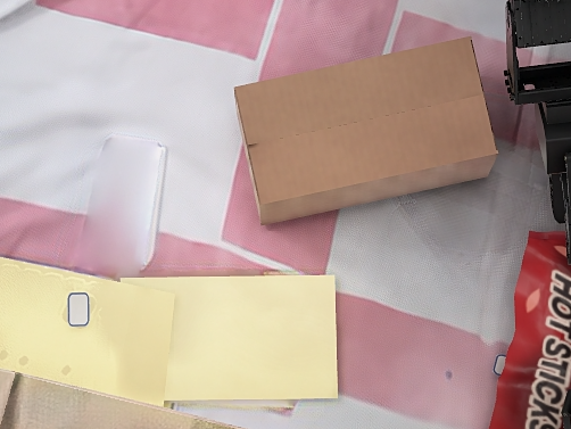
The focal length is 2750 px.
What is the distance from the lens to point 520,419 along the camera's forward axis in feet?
8.084

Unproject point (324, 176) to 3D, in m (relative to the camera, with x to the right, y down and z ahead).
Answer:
(0.034, -0.032, 2.385)

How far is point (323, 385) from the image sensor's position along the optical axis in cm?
249.3

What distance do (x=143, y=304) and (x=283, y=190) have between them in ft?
0.661

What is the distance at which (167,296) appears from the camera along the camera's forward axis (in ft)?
8.211

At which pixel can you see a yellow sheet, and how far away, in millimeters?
(298, 351), 2497 millimeters

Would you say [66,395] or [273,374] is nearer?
[66,395]

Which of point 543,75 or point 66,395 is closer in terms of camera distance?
point 66,395

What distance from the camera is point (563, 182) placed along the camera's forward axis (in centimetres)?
239.5

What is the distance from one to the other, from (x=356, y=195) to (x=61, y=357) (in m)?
0.307

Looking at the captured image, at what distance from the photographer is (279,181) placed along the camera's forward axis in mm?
2384

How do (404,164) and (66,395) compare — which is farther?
(404,164)

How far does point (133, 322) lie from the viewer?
2500mm

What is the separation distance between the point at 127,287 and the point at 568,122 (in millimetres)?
435

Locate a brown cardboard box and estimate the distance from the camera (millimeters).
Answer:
[385, 146], 2388 millimeters

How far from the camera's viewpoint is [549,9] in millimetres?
2314

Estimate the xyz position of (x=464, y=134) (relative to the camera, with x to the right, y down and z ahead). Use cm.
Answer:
(15.5, -6.9, 238.9)

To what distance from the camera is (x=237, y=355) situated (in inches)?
98.29

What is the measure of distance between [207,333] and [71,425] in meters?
0.447
